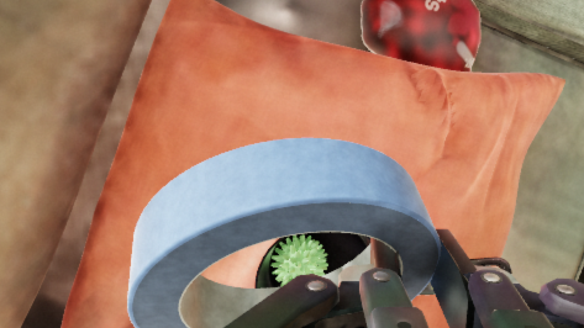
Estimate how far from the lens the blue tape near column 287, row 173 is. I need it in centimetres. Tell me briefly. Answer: 12.0 cm or so.
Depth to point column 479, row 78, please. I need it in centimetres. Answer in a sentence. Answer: The depth is 34.3 cm.
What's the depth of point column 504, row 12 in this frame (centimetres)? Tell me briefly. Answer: Roughly 44.2 cm.
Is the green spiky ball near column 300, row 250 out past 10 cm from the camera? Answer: yes
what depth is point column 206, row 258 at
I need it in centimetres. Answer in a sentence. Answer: I'd estimate 12.5 cm.
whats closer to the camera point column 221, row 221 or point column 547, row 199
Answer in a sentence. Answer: Pretty sure it's point column 221, row 221.
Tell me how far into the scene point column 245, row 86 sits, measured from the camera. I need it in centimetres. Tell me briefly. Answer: Somewhere near 32.8 cm.
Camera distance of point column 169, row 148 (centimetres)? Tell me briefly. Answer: Estimated at 33.9 cm.
